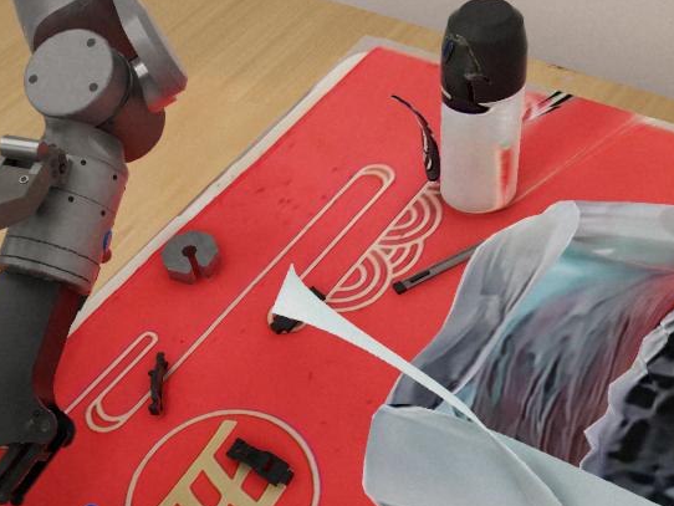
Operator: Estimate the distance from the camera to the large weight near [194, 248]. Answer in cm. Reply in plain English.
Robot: Seen from the camera, the large weight near [194, 248] lies at a depth of 82.6 cm.
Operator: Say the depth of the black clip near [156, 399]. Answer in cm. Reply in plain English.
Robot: From the look of it, the black clip near [156, 399] is 71.5 cm from the camera.
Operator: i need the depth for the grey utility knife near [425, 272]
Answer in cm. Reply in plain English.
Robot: The depth of the grey utility knife near [425, 272] is 79.0 cm.
